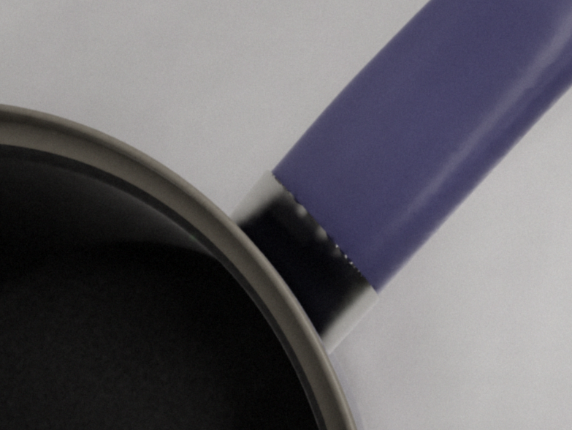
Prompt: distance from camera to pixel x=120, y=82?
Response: About 215 millimeters.

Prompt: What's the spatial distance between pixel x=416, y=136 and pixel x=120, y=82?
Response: About 152 millimeters.

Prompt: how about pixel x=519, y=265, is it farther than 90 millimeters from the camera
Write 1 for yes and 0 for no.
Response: 1

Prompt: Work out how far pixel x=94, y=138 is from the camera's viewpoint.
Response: About 102 millimeters.

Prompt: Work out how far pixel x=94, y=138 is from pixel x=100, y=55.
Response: About 132 millimeters.

